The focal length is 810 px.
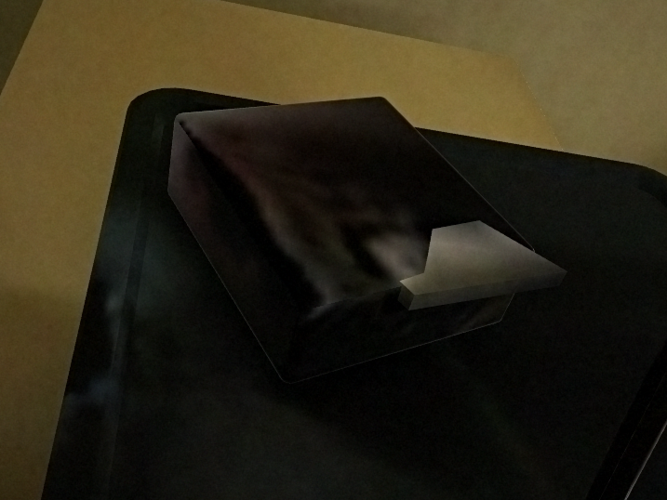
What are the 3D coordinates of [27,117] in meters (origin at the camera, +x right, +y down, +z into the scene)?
(-0.283, -0.123, 0.750)

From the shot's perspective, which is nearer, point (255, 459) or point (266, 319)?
point (255, 459)

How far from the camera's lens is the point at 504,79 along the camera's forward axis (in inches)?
42.40

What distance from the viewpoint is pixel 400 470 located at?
0.978 feet

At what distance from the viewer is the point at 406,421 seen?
0.318 metres

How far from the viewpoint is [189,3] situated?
1023mm

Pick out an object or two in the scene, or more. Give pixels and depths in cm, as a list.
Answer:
- dark rectangular box (361, 190): 34.2 cm

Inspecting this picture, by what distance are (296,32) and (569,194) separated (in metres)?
0.626

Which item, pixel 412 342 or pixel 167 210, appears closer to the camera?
pixel 412 342

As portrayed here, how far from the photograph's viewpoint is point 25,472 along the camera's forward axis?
1.544ft

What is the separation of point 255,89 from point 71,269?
0.360m

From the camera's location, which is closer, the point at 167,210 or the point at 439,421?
the point at 439,421

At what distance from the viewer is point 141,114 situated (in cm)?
42.9

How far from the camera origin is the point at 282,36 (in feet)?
3.326

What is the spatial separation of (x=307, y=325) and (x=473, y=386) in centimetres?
9.4

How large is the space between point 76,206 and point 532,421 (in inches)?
18.06

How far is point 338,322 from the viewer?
29.4cm

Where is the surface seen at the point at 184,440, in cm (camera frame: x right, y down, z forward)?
(-5.3, 6.8, 28.5)
